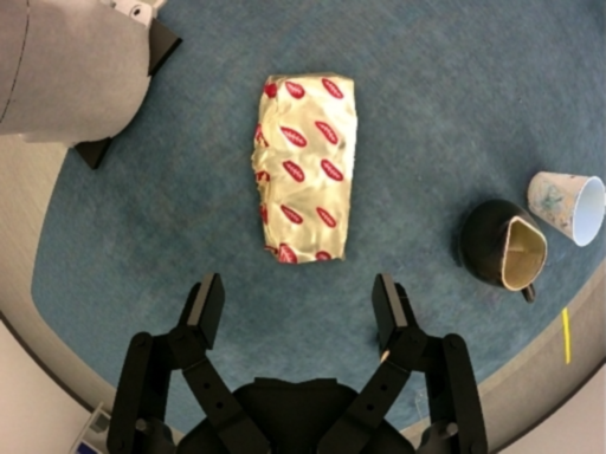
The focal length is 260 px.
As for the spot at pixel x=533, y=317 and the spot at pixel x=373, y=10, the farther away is the spot at pixel x=533, y=317.
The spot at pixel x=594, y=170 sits 20.6 cm from the camera.
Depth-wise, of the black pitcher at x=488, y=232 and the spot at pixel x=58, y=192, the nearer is the black pitcher at x=488, y=232.
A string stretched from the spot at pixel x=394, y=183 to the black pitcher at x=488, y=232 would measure 9.9 cm.
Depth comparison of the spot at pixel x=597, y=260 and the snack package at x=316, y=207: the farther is the spot at pixel x=597, y=260.
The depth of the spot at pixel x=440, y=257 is 25.5 cm.
